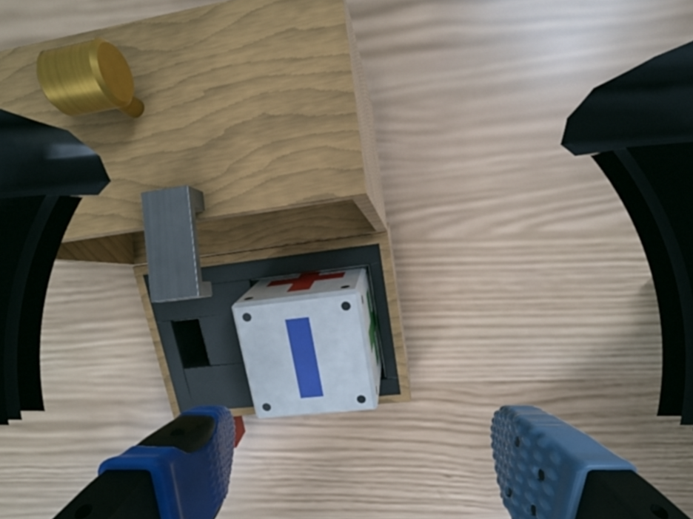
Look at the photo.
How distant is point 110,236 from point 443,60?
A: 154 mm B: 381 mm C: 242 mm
A

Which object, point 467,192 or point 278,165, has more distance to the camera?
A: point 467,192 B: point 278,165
A

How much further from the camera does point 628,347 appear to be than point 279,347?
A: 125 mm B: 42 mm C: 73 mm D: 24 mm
B

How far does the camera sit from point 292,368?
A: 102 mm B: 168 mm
B

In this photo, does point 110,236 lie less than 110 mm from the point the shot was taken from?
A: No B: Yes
A

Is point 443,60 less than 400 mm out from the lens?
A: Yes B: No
A

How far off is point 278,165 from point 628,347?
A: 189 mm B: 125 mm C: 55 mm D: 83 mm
A

